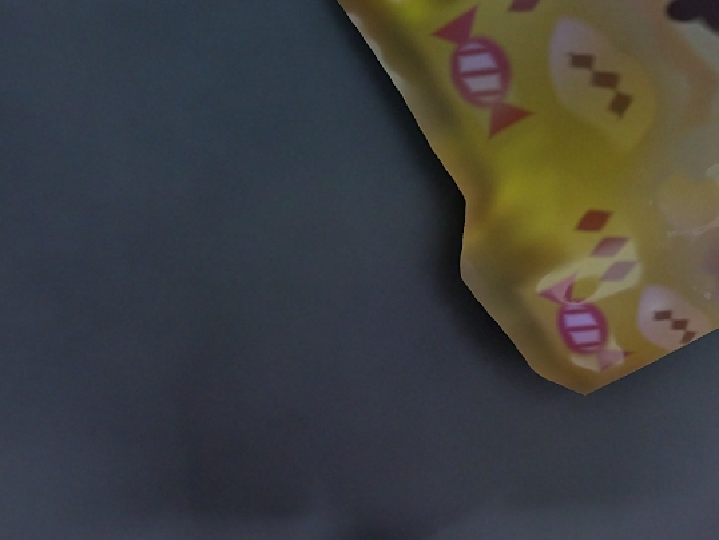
What's the range from the camera to the point at column 445, row 349? Measure in inches. Just the number. -> 3.8
Let me know the depth of the point at column 652, row 408. Measure in inches. Just the number. -> 3.9
Tell me the distance from the viewpoint to the point at column 659, row 245. Measure in inches. Just the number. -> 3.2
How far apart, point to point, are the point at column 445, row 349 and the point at column 159, row 62? Measure in inches. Just the number. -> 1.9
what is distance of the point at column 266, row 496 to the camera
Measure in inches. Just the number. -> 4.1
How far from the camera would you say the point at column 294, row 330 is? Measure in inches. Just the number. -> 3.7
What depth would a depth sensor at the camera report for the point at column 565, row 361? Measure in inches. Just the number. -> 3.5
